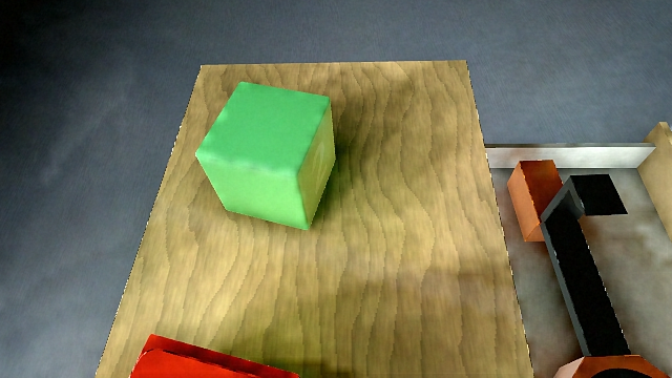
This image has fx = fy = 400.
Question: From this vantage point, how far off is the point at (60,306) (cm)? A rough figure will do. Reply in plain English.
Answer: The scene depth at the point at (60,306) is 19 cm.

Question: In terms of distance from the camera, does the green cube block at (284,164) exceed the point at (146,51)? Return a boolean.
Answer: false

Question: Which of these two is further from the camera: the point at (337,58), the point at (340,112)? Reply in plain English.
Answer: Comparing the point at (340,112) and the point at (337,58), the more distant object is the point at (337,58).

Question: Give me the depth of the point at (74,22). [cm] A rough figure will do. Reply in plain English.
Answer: The scene depth at the point at (74,22) is 32 cm.

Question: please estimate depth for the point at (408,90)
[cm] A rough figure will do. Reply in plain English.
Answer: The range from the camera to the point at (408,90) is 16 cm.

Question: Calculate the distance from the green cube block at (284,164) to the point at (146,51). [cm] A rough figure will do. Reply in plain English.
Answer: The 3D distance between the green cube block at (284,164) and the point at (146,51) comes to 25 cm.

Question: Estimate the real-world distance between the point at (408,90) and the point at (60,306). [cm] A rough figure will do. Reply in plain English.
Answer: A string stretched from the point at (408,90) to the point at (60,306) would measure 19 cm.

